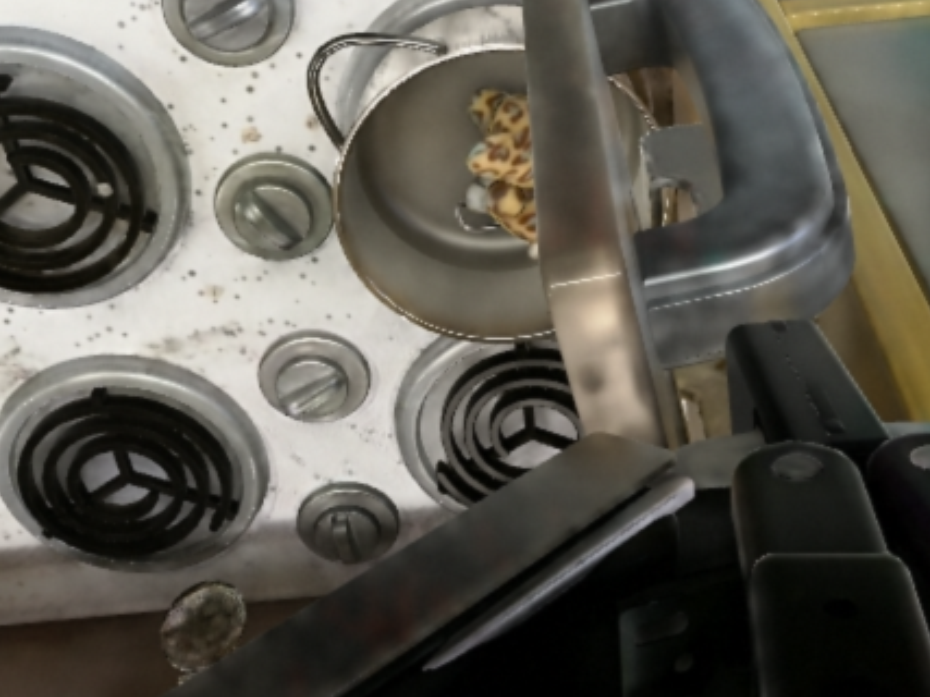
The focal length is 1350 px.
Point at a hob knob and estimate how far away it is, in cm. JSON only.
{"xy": [301, 386], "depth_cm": 64.1}
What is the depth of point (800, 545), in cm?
11.1
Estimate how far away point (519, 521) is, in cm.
11.1
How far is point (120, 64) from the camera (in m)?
0.562
